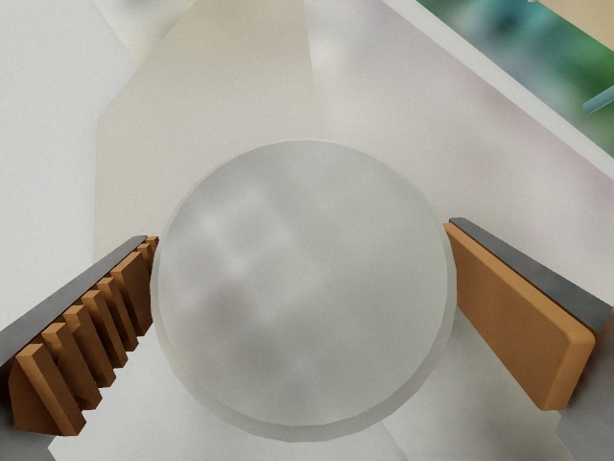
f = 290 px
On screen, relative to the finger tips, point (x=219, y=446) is lower.
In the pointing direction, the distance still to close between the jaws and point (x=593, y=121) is 5 cm.
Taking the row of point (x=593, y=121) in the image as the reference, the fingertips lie below it.
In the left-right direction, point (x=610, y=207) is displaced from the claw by 11 cm right.
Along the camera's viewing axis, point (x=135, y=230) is 10 cm out.
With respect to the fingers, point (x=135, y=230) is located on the left.
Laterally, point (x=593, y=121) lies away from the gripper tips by 12 cm right.
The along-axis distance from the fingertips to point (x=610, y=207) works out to 3 cm.
